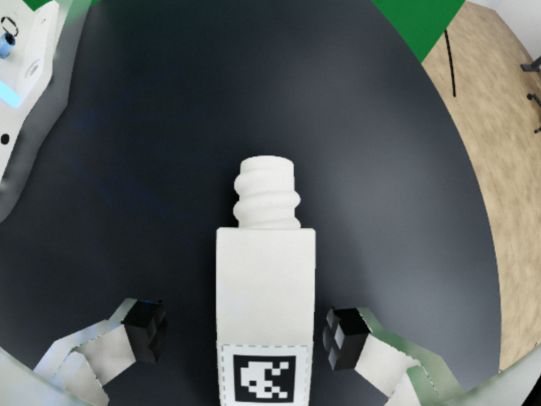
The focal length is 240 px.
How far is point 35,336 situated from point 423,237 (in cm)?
24.7

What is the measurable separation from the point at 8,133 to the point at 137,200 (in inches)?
4.27

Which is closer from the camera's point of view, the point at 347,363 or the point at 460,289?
the point at 347,363

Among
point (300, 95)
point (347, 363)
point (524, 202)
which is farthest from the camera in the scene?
point (524, 202)

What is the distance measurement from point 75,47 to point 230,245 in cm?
21.6

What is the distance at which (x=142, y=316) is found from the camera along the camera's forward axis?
6.5cm

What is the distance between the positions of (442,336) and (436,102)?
0.446 feet

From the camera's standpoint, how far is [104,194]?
0.104m

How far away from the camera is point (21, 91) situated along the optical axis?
0.265 feet

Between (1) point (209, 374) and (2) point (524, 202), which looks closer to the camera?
(1) point (209, 374)

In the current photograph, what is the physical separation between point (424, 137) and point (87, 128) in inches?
7.75

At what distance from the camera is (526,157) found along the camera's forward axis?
901mm

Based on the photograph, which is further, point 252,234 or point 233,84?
point 233,84

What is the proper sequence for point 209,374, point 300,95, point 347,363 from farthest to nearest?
point 300,95, point 209,374, point 347,363

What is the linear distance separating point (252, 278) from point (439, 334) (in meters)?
0.109

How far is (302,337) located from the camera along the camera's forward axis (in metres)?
0.065

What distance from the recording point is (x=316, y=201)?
104 mm

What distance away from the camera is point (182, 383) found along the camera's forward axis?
0.088 meters

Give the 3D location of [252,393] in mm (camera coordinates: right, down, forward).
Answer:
(-6, 62, 61)

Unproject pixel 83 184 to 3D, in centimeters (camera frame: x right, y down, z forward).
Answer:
(-10.5, -1.0, 10.5)

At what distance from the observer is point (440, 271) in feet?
0.320

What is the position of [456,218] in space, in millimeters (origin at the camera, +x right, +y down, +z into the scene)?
(101, 9, 102)

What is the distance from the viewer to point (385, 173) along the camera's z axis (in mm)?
106
